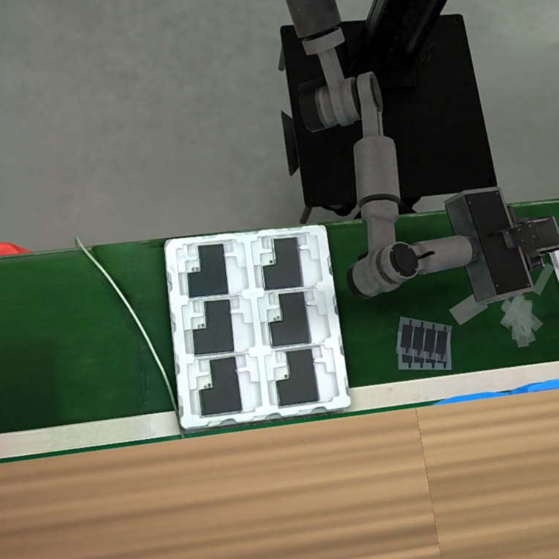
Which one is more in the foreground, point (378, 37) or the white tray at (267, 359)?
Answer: The white tray at (267, 359)
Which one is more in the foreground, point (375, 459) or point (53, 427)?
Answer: Point (375, 459)
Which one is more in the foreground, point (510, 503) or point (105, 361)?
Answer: Point (510, 503)
